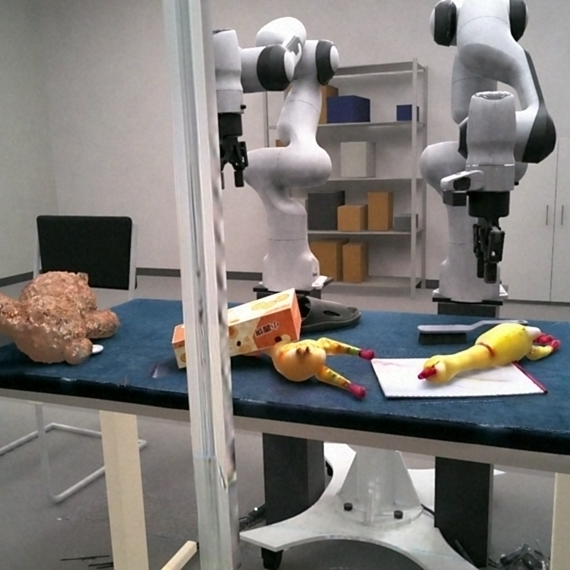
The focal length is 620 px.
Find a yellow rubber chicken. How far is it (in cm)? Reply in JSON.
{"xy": [309, 361], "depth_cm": 97.7}
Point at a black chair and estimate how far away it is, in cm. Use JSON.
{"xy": [91, 251], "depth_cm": 237.5}
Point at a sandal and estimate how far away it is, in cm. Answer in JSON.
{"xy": [318, 320], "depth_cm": 128.8}
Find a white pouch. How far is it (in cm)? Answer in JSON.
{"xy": [402, 385], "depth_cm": 97.0}
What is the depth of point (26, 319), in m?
1.101
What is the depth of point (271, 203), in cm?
168.2
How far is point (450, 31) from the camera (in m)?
1.424
